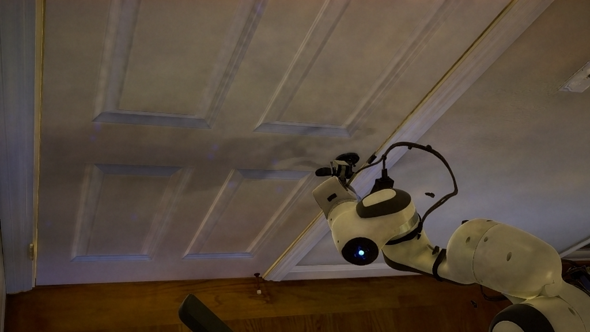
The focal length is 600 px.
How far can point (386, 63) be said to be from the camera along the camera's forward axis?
122.0 cm

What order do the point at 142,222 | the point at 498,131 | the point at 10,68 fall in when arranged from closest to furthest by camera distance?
the point at 10,68
the point at 498,131
the point at 142,222

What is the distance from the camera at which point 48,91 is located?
1121mm

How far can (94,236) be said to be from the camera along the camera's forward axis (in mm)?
1717

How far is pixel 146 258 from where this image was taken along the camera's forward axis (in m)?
1.944

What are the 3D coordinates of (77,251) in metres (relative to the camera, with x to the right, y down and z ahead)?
(-0.664, 0.259, 1.819)

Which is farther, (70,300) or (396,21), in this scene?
(70,300)

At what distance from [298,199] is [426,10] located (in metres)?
0.780

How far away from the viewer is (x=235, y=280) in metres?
2.260

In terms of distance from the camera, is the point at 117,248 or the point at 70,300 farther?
the point at 70,300

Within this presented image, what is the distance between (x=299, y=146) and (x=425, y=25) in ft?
1.476

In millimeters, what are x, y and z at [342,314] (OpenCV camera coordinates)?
(187, 587, 2349)

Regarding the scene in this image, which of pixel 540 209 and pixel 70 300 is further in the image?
pixel 540 209

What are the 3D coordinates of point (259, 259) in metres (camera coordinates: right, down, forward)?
(-0.126, 0.330, 2.115)

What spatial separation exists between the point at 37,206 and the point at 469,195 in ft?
4.202

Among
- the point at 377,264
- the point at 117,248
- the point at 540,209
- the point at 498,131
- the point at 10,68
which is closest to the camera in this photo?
the point at 10,68

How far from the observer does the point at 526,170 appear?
5.979 feet

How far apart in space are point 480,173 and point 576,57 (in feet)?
1.754

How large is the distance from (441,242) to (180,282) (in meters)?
0.997

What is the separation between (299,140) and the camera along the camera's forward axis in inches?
56.43

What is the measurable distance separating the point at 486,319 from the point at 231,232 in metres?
1.340

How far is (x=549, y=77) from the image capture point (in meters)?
1.376

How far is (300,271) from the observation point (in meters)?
2.271
